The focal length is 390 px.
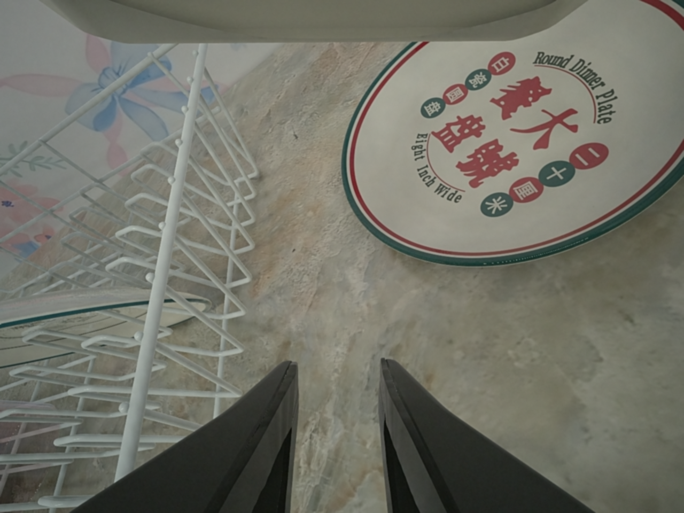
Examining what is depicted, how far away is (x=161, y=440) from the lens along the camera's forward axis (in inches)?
8.10

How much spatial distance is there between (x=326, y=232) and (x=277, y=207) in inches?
2.49

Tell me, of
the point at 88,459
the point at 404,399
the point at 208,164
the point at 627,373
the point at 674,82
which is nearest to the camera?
the point at 404,399

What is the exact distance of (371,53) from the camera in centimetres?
34.7

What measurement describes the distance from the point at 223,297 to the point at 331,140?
15.6 cm

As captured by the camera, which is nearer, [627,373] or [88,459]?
[627,373]

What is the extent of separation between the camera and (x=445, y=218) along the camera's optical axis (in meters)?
0.224

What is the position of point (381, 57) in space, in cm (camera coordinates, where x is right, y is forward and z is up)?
(3.4, 33.7, 17.2)

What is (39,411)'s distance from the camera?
240 mm

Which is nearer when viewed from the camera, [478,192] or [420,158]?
[478,192]

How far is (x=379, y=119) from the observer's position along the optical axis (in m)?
0.278

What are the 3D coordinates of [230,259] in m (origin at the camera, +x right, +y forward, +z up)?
(-0.082, 0.286, -0.002)

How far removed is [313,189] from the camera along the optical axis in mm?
310

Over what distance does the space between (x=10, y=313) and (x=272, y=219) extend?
18.3cm

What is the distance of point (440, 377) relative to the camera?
20.0 centimetres

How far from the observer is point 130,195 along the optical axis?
1.558ft

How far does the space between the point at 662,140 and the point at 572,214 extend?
49 millimetres
